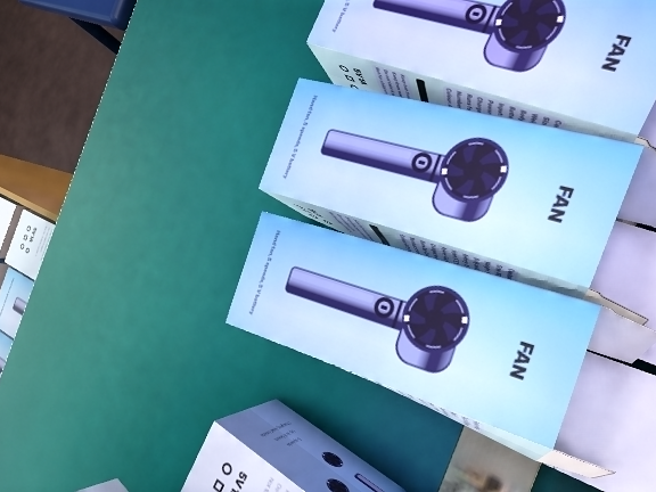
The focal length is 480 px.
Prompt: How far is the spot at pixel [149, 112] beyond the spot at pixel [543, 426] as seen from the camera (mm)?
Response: By about 180 millimeters.

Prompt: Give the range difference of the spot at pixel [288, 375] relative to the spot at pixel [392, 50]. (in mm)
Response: It's 67 millimeters deeper.

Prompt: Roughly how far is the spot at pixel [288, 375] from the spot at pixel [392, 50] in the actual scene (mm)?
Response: Roughly 190 millimeters in a straight line.

